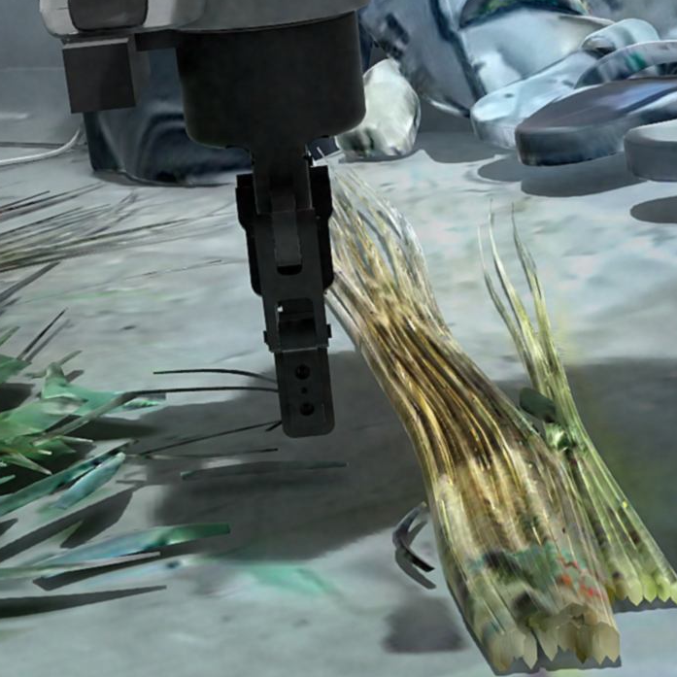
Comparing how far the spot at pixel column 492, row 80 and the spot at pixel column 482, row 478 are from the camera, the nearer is the spot at pixel column 482, row 478.
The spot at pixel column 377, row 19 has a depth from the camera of 137 cm.
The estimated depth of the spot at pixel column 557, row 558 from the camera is 64 cm.
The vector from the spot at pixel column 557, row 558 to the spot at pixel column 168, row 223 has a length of 68 cm.
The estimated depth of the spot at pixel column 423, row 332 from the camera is 91 cm.
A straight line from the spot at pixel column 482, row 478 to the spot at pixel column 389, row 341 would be 20 cm long.
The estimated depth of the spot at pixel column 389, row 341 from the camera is 92 cm.
